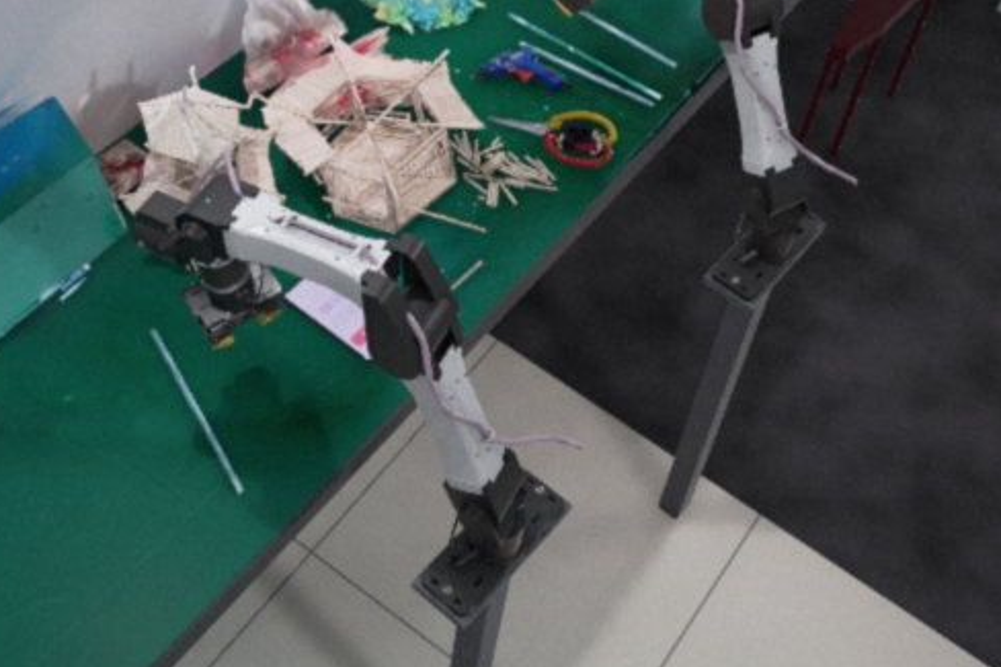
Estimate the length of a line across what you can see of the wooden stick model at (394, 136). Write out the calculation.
Actual size ≈ 26.7 cm
Opposite edges: (328, 57), (442, 194)
Size in the image = √((442 - 328)² + (194 - 57)²) = 178 px
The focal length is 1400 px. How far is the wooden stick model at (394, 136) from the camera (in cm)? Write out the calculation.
Depth = focal length × actual size / size in the image = 1400 × 26.7 / 178 = 210.0 cm
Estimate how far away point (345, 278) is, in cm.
142.5
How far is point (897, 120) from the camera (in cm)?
329.4
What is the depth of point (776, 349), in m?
2.83
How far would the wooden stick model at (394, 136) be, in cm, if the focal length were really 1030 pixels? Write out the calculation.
Depth = focal length × actual size / size in the image = 1030 × 26.7 / 178 = 154.5 cm
